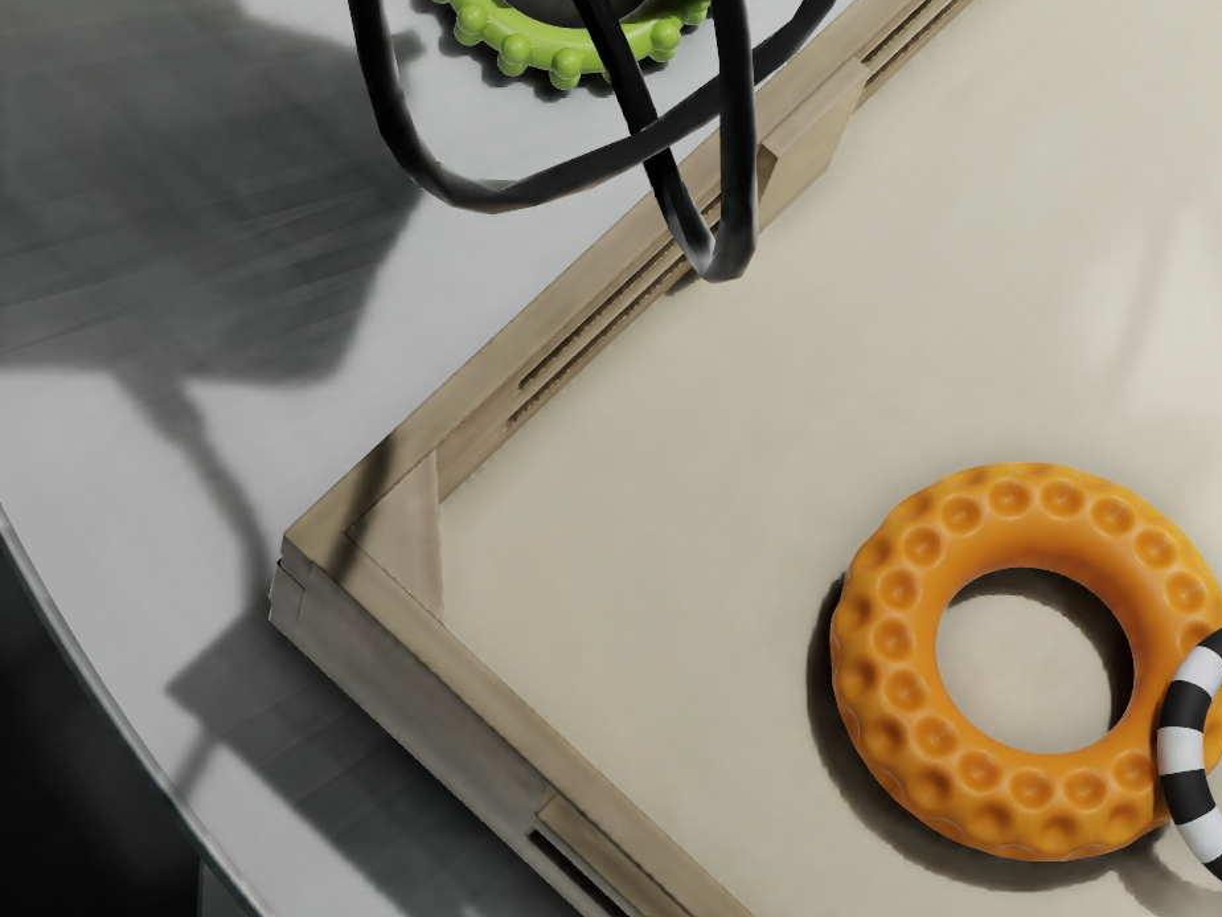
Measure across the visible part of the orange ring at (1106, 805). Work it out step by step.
Real size ≈ 8.7 cm
Edges: (962, 844), (1078, 469)
Size in pixels = √((1078 - 962)² + (844 - 469)²) = 393 px
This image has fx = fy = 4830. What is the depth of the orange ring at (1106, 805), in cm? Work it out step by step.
Distance = focal length × real size / size in pixels = 4830 × 8.7 / 393 = 106.9 cm
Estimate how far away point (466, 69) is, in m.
1.081
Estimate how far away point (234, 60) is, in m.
1.073
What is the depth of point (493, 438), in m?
1.029
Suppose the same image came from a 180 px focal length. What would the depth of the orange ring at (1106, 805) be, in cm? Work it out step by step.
Distance = focal length × real size / size in pixels = 180 × 8.7 / 393 = 4.0 cm
